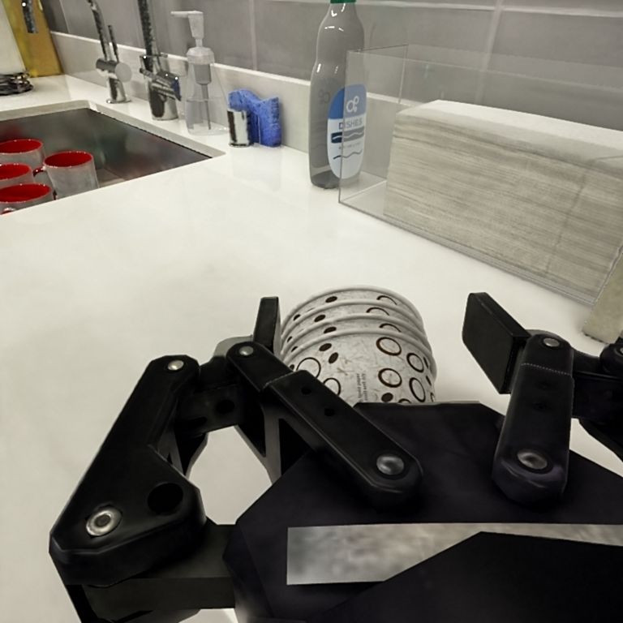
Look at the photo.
Could you estimate how far the small chrome faucet at column 113, row 69 is from the camera?
A) 53.2 cm
B) 89.7 cm
B)

how far apart the blue sponge at column 268, row 120 and the clear pump soap dispenser at column 208, row 106
A) 12.8 cm
B) 19.5 cm
A)

i need the depth for the spot at pixel column 575, row 48
A) 40.6 cm
B) 17.2 cm
C) 26.5 cm
D) 11.2 cm
A)

What depth does the camera see the chrome faucet fixture at column 175, row 87 at?
A) 76.4 cm
B) 48.8 cm
A)

Which is closer: the spot at pixel column 338, row 311, the blue sponge at column 268, row 120?
A) the blue sponge at column 268, row 120
B) the spot at pixel column 338, row 311
B)

Could you estimate how much farther the spot at pixel column 15, row 204 is from the camera than the spot at pixel column 456, row 502?
A) 31.8 cm
B) 16.7 cm
C) 60.8 cm
C)

